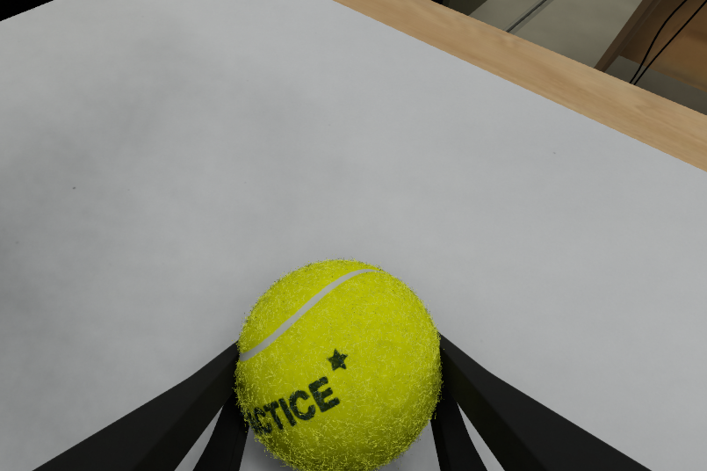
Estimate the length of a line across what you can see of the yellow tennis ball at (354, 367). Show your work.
Actual size: about 5.7 cm
Edge pixels: (236, 376), (442, 362)
Apparent size = sqrt((442 - 236)^2 + (376 - 362)^2) = 206 px
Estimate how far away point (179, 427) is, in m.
0.061
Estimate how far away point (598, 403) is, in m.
0.137
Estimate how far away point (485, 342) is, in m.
0.148
